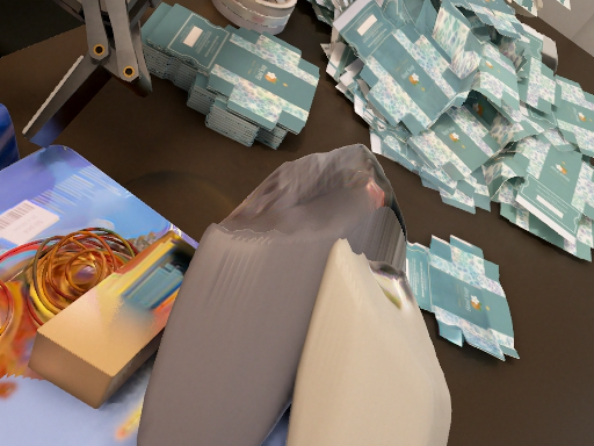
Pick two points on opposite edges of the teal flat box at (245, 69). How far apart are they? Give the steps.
True size ≈ 16.1 cm
Edges: (157, 24), (311, 102)
Size in the image = √((311 − 157)² + (102 − 24)²) = 173 px
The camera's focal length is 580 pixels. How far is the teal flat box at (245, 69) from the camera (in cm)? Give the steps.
Depth = focal length × true size ÷ size in the image = 580 × 16.1 ÷ 173 = 54.0 cm
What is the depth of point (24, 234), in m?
0.312
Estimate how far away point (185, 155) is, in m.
0.496
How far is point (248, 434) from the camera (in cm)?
26.3
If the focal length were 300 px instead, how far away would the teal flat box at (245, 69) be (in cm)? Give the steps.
Depth = focal length × true size ÷ size in the image = 300 × 16.1 ÷ 173 = 27.9 cm
